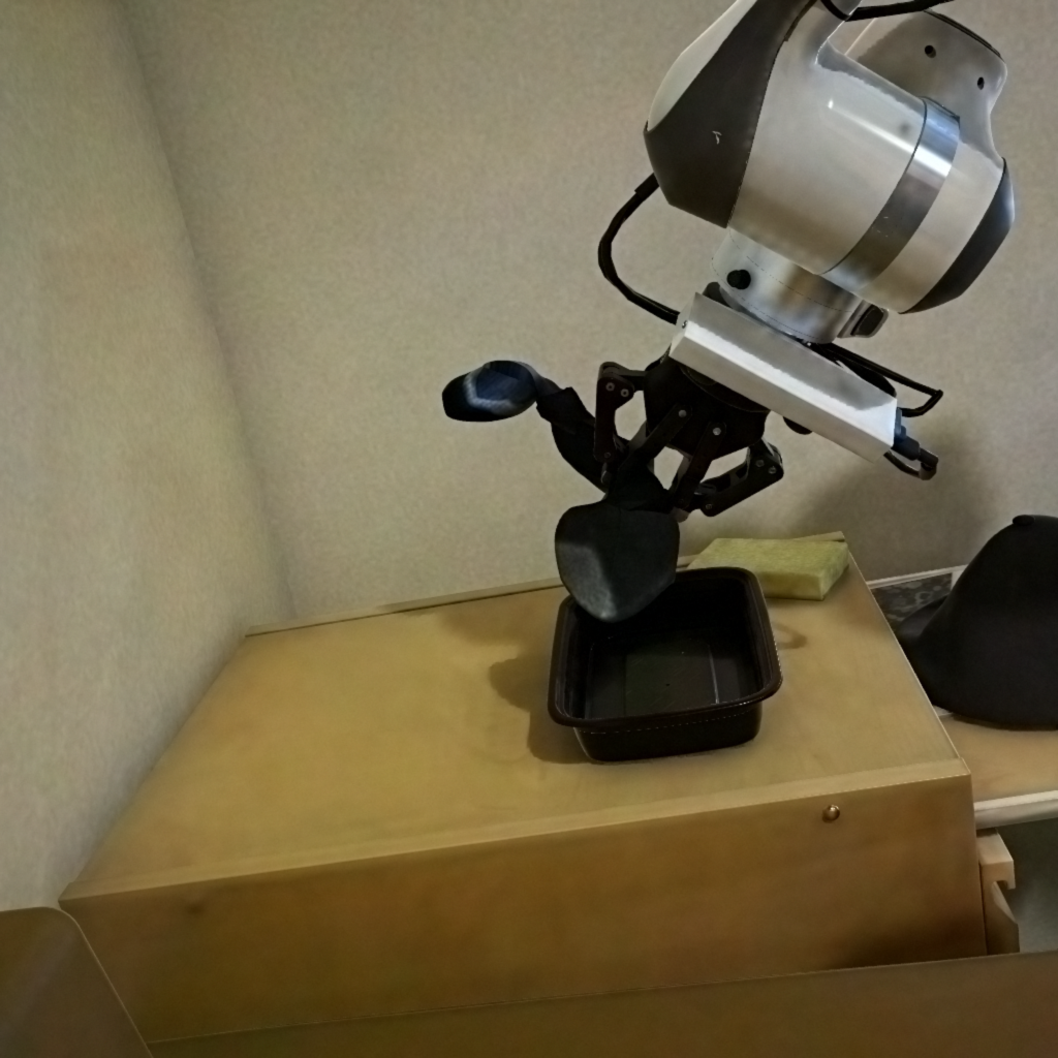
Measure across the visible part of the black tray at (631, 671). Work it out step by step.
Real span ≈ 15.2 cm
Opposite edges: (547, 685), (776, 647)
Apparent span = √((776 − 547)² + (685 − 647)²) = 232 px
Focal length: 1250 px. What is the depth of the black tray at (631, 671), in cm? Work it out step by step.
Depth = focal length × real span ÷ apparent span = 1250 × 15.2 ÷ 232 = 81.9 cm
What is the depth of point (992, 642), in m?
0.82
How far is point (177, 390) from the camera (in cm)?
105.7
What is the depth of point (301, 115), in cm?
108.4
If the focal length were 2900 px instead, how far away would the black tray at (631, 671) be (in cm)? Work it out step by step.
Depth = focal length × real span ÷ apparent span = 2900 × 15.2 ÷ 232 = 190.0 cm
